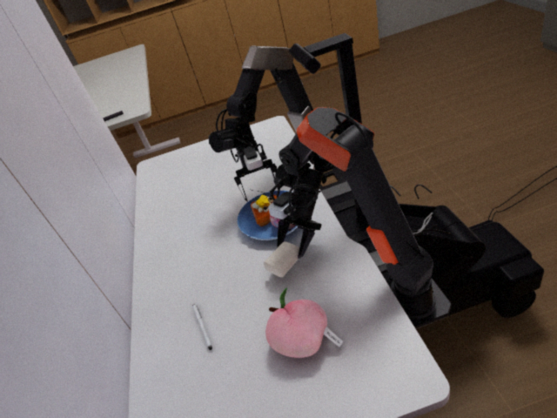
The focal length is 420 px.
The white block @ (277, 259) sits 99.6 centimeters from the camera.
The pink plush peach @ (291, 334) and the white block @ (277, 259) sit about 22.0 centimeters from each other.
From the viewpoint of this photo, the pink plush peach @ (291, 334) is 81.8 centimeters away.
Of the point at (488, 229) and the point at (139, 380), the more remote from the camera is the point at (488, 229).
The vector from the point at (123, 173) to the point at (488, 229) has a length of 133.1 centimeters.
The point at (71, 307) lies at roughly 77.3 centimeters from the camera.
